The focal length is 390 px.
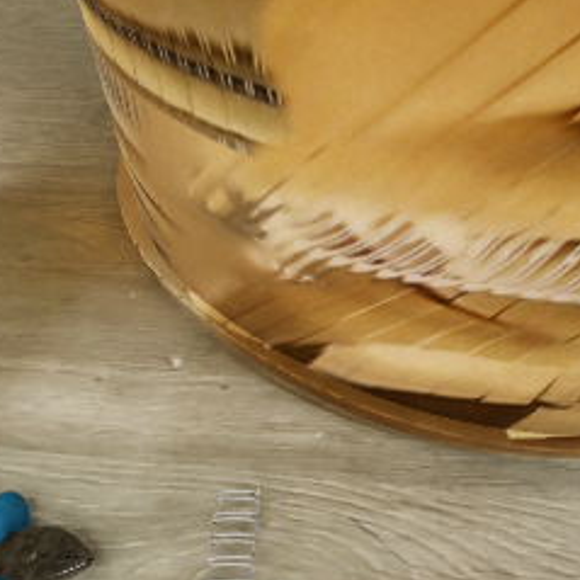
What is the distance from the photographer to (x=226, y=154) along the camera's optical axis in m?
0.151

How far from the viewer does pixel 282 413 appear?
0.596 ft

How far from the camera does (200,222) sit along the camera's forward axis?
7.32 inches

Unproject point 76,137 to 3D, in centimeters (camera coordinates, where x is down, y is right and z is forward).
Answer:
(-10.3, -16.2, 38.0)

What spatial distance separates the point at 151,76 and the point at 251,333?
10.2 centimetres

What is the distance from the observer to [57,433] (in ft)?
0.613

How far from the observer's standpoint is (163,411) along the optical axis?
0.622ft

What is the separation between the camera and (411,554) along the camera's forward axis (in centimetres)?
12.9

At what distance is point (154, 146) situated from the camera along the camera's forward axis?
0.187 meters

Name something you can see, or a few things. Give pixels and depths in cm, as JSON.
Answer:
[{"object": "blue handled pliers", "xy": [3, 530], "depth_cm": 14.1}]

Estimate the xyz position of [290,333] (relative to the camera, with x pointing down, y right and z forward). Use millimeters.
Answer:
(25, 2, 180)

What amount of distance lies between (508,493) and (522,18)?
156 mm

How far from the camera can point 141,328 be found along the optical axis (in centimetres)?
22.9

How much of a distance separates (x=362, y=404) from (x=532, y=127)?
11.5 centimetres

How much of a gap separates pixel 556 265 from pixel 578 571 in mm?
121
